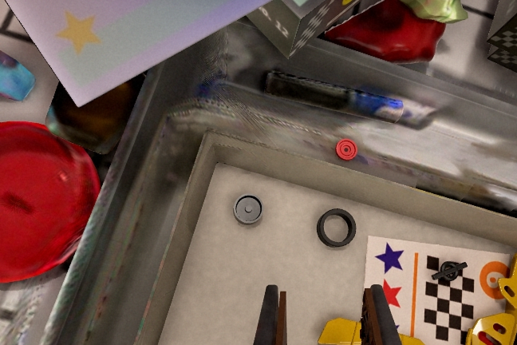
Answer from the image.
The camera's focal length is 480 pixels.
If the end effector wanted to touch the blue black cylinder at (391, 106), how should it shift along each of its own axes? 43 mm to the right, 43 mm up and 133 mm forward
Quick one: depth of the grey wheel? 256 mm
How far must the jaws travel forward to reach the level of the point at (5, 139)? 98 mm
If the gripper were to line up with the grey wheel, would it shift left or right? left
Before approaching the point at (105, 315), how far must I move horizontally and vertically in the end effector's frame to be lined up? 104 mm to the left and 42 mm down
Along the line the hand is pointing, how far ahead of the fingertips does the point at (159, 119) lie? 104 mm
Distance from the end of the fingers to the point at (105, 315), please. 125 mm
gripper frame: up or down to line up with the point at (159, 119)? up
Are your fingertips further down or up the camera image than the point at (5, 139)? down
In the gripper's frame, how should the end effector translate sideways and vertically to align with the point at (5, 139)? 160 mm to the left and 34 mm up
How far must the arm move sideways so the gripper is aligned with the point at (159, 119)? 82 mm to the left
